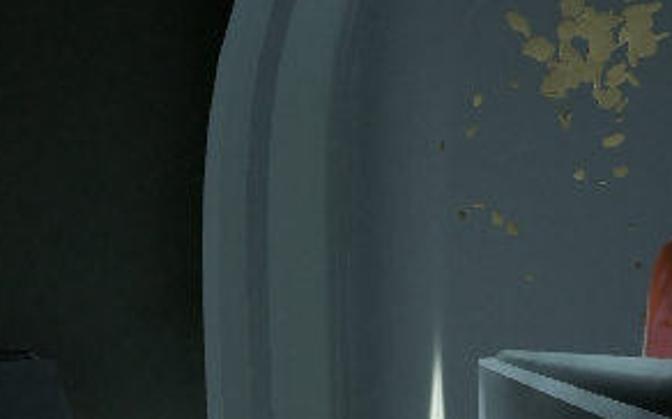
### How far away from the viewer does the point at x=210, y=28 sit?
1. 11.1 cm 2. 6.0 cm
1

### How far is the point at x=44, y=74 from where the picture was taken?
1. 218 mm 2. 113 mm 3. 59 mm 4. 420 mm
2

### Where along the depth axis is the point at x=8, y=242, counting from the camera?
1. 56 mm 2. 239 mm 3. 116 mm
3

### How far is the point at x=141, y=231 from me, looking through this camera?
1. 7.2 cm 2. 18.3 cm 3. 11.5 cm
3

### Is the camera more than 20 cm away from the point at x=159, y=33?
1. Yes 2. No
2

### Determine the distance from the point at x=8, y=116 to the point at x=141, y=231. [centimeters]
1.3 cm.

